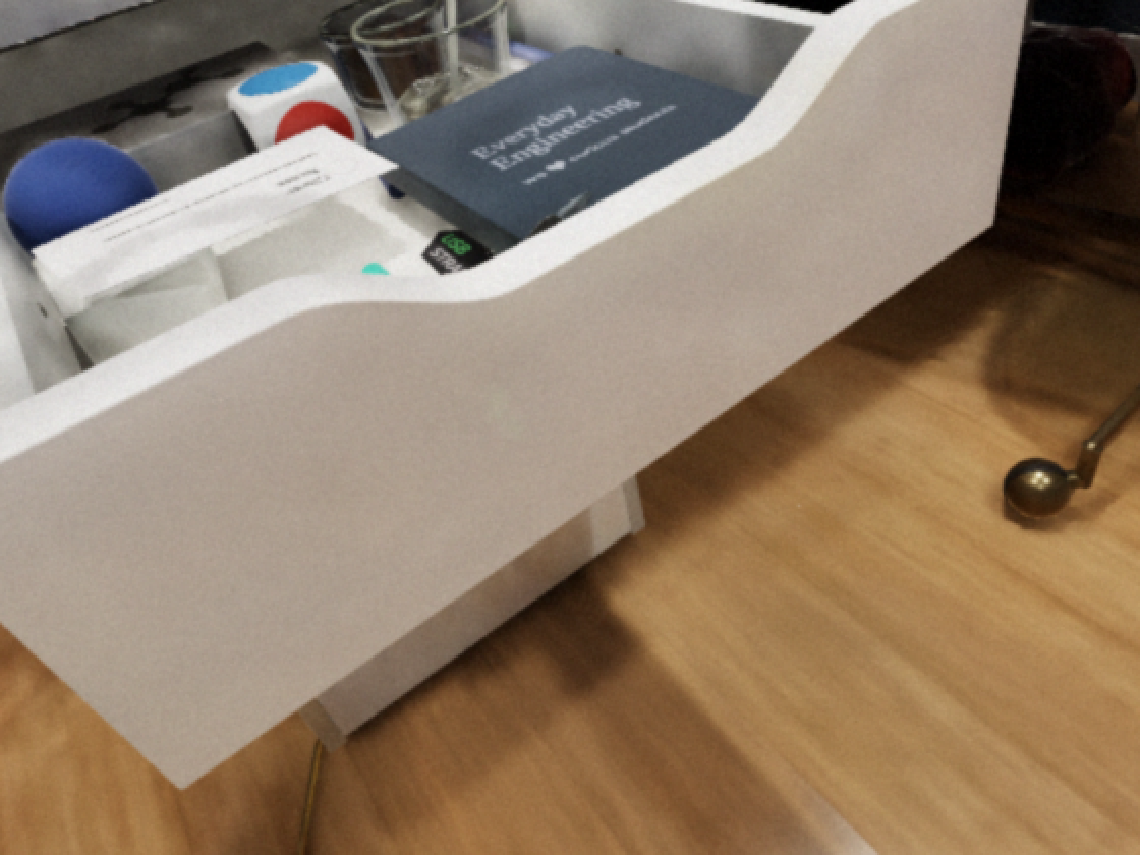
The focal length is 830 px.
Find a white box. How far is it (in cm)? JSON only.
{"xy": [125, 269], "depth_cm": 30.8}
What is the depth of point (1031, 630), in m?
0.703
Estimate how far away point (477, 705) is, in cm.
73.9
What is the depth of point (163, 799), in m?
0.722
